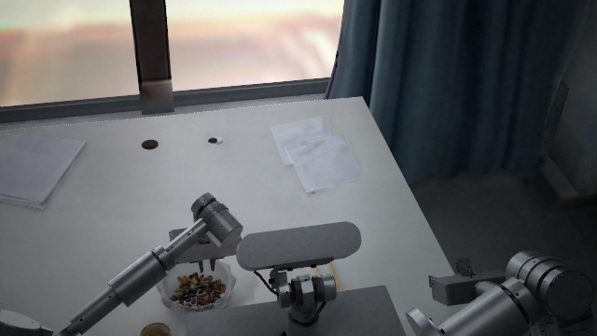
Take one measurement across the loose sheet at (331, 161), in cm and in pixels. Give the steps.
True size ≈ 19.5 cm
Opposite edges: (295, 170), (357, 156)
Size in the image = sqrt((357 - 295)^2 + (170 - 156)^2) = 64 px
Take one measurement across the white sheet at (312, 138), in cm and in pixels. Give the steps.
True size ≈ 17.7 cm
Opposite edges: (277, 146), (332, 135)
Size in the image = sqrt((332 - 277)^2 + (146 - 135)^2) = 56 px
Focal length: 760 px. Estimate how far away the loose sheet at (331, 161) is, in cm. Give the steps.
Depth = focal length * true size / size in the image = 760 * 19.5 / 64 = 231.6 cm
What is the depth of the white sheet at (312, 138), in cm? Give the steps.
Depth = focal length * true size / size in the image = 760 * 17.7 / 56 = 240.2 cm
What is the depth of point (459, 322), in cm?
111.4
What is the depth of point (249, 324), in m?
1.046
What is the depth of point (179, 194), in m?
2.082
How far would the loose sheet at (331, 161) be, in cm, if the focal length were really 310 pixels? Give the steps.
Depth = focal length * true size / size in the image = 310 * 19.5 / 64 = 94.5 cm
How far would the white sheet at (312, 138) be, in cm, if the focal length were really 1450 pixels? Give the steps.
Depth = focal length * true size / size in the image = 1450 * 17.7 / 56 = 458.3 cm
